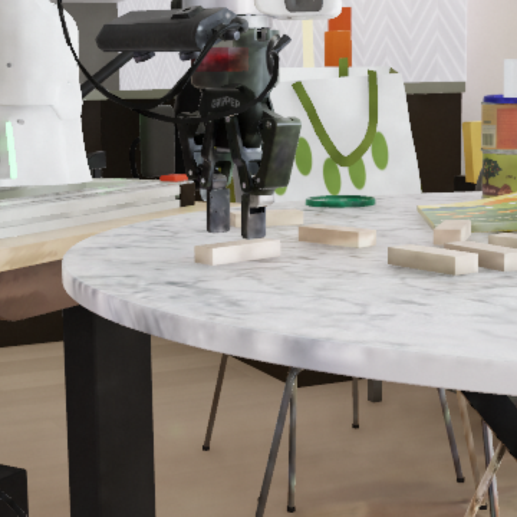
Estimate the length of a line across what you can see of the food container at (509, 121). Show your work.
Actual size ~ 5.9 cm
Opposite edges: (515, 103), (515, 151)
Size in the image = 151 - 103 = 48 px
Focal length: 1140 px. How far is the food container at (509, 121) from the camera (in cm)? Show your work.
Depth = focal length * actual size / size in the image = 1140 * 5.9 / 48 = 140.1 cm
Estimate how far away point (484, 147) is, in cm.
143.3
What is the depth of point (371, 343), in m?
0.646
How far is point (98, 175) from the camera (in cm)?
193.3
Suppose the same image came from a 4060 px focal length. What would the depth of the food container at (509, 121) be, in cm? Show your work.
Depth = focal length * actual size / size in the image = 4060 * 5.9 / 48 = 499.0 cm
